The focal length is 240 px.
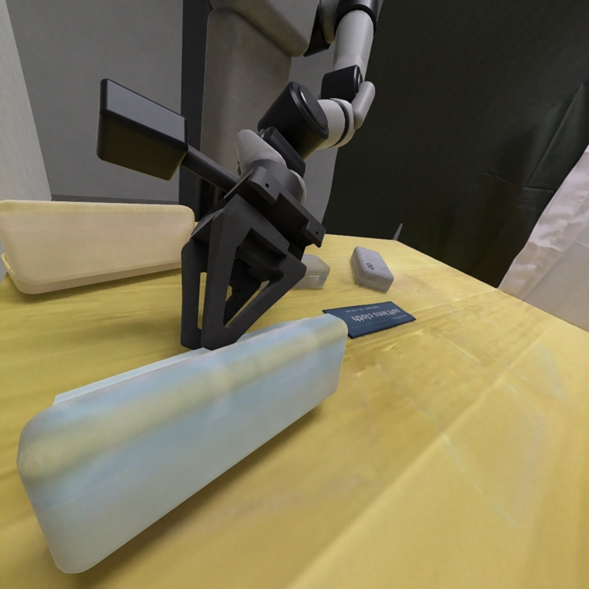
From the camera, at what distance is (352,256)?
1.819 ft

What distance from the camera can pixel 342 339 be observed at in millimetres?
159

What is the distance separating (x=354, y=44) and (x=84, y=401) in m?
0.667

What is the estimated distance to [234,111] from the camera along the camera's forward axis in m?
0.476

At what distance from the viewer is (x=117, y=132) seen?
12.4 cm

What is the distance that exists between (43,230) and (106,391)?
0.652ft

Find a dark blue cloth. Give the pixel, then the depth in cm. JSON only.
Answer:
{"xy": [376, 320], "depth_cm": 34.2}

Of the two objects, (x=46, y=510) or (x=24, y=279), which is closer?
(x=46, y=510)

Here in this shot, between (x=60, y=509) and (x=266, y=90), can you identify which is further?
(x=266, y=90)

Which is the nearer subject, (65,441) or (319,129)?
(65,441)

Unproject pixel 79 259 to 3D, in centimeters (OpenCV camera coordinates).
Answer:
(-20.0, -3.2, 21.9)

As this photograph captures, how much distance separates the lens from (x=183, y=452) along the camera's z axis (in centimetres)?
9.5

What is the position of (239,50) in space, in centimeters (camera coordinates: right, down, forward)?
(-10.0, -44.5, 43.0)

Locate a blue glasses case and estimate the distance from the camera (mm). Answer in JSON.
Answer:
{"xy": [75, 489], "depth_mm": 71}

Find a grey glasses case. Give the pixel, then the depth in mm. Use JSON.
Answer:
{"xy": [366, 263], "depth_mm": 454}

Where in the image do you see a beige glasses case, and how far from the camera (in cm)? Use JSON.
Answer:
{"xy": [93, 244], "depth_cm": 22.4}

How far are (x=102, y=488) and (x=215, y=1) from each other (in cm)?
66.5

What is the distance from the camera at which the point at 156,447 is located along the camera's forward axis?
3.37 inches

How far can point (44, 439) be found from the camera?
0.219ft

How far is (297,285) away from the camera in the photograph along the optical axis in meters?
0.360

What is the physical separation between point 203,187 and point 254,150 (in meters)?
0.516
